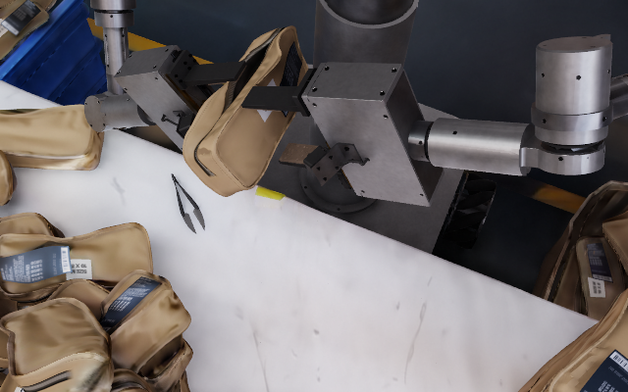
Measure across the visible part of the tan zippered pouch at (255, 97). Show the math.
Real size ≈ 20.3 cm
Endpoints: (207, 186), (294, 26)
Size in pixels = √((294 − 207)² + (186 − 26)²) = 182 px
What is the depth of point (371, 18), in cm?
99.5
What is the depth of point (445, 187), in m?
1.52
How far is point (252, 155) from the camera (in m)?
0.71
